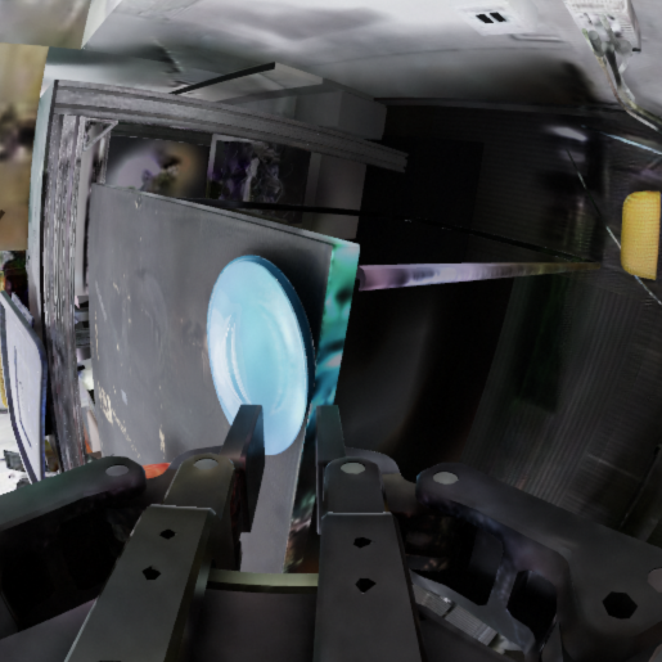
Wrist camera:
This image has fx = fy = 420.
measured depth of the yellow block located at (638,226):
58.1 cm.
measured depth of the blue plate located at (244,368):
22.2 cm.
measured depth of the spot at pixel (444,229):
94.5 cm.
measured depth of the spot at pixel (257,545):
26.9 cm.
